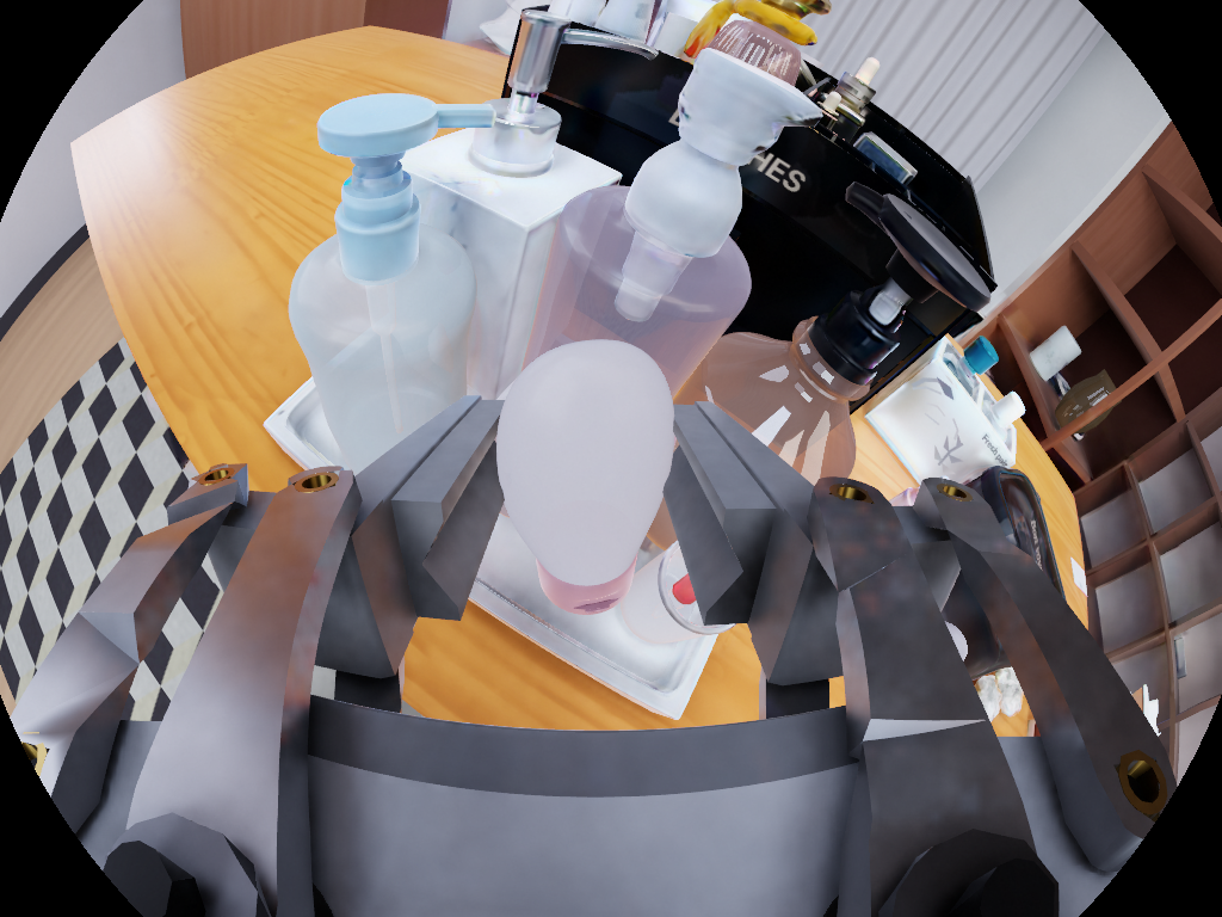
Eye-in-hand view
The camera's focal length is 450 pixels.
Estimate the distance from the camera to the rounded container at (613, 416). 8.7 centimeters
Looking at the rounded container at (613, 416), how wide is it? 3.9 centimeters
